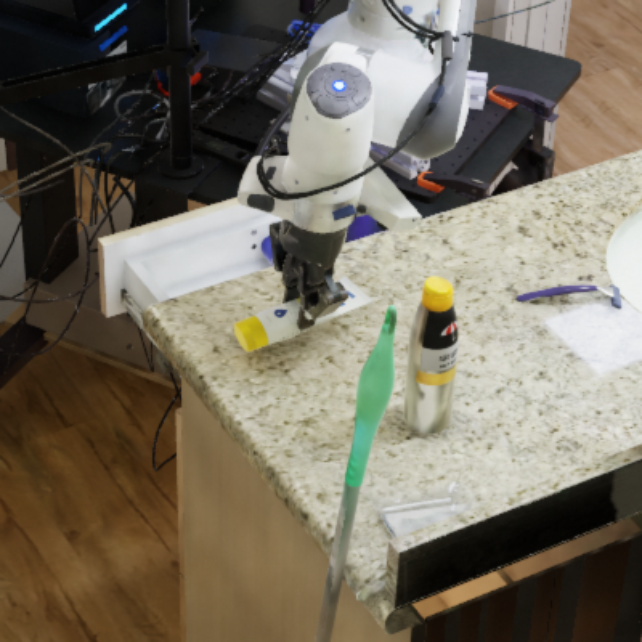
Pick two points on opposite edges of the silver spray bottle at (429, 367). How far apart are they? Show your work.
Physical size ≈ 5.4 cm
Endpoints: (406, 366), (455, 369)
Apparent size = sqrt((455 - 406)^2 + (369 - 366)^2) = 49 px
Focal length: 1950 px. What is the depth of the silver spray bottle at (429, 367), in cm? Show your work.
Depth = focal length * physical size / apparent size = 1950 * 5.4 / 49 = 214.9 cm
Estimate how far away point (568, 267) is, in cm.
241.0
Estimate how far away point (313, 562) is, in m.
2.182
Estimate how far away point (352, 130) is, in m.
2.013
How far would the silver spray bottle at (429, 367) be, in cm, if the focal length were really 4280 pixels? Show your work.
Depth = focal length * physical size / apparent size = 4280 * 5.4 / 49 = 471.7 cm
